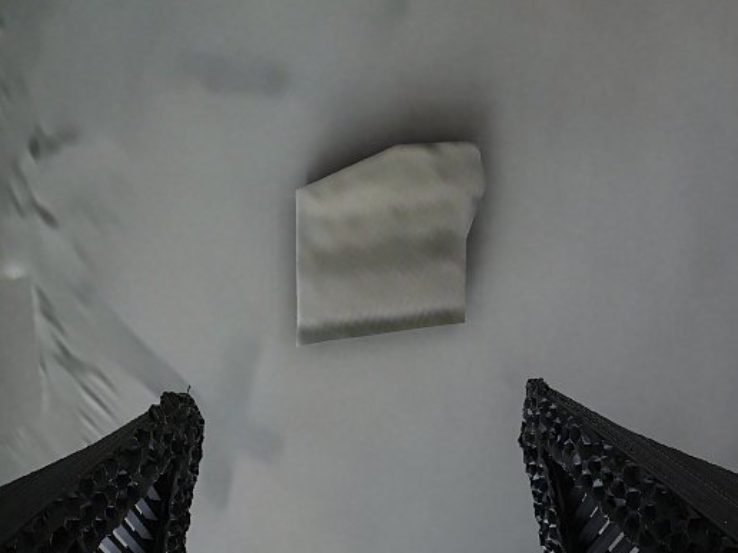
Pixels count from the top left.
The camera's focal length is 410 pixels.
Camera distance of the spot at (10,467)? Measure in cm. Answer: Depth: 14.5 centimetres.
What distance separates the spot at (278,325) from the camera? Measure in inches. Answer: It's 5.8 inches away.
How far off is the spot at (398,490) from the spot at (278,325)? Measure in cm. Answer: About 8.6 centimetres apart.
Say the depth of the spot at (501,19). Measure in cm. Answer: It's roughly 14.2 centimetres from the lens.
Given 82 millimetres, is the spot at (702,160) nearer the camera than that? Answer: No
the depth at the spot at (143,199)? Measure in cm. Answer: Approximately 14.0 centimetres.
